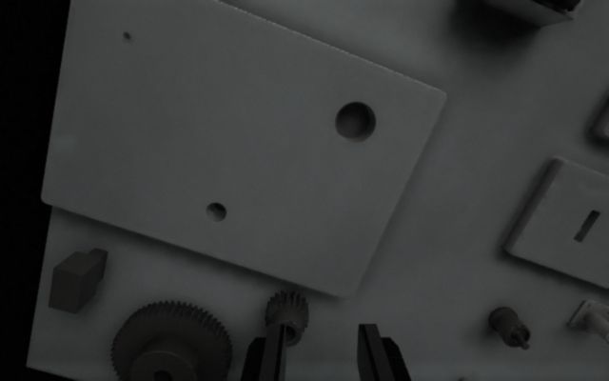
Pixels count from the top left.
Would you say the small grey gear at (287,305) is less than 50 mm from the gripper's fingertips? yes
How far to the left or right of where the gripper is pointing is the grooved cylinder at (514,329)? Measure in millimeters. right: 99
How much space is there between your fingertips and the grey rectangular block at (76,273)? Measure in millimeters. 111
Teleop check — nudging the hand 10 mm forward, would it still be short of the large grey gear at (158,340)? yes
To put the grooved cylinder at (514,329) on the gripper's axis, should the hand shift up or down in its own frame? down
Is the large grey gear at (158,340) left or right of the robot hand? left
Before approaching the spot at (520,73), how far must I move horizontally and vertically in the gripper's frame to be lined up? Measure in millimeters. right: 87 and up: 109
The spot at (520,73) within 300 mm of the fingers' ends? yes
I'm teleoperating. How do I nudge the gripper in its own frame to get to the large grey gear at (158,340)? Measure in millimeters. left: 82, down: 21 and forward: 32
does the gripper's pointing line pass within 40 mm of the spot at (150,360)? no
